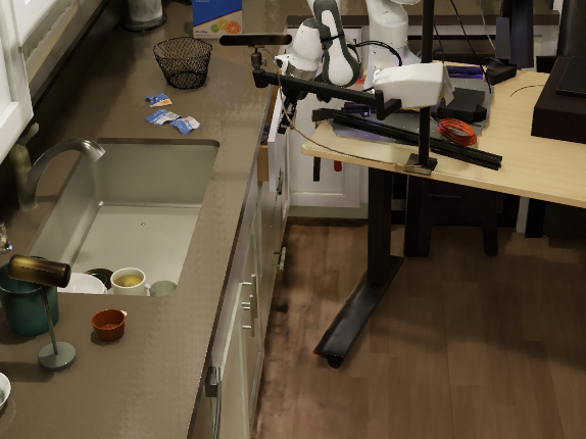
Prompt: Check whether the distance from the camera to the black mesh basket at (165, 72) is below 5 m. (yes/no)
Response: yes

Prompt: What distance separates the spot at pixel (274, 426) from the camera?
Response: 2.99 m from the camera.

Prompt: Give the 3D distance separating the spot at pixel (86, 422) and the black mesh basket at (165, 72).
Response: Around 1.51 m.

